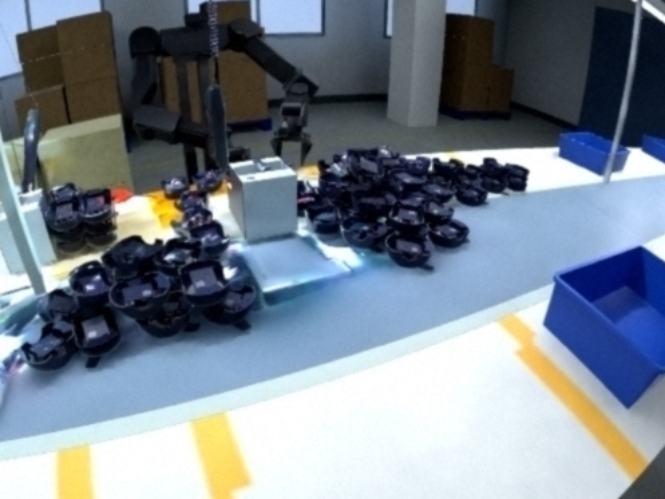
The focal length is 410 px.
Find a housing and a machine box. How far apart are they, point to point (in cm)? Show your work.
Housing: at (92, 335), depth ≈ 62.6 cm
Machine box: at (258, 181), depth ≈ 84.3 cm
Difference in the image plane ≈ 39.5 cm
Depth difference = 84.3 − 62.6 = 21.7 cm
Straight-line distance = √(difference in the image plane² + depth difference²) = √(39.5² + 21.7²) = 45.1 cm
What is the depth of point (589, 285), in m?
0.677
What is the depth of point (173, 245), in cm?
78.7
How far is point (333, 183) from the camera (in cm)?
100.6
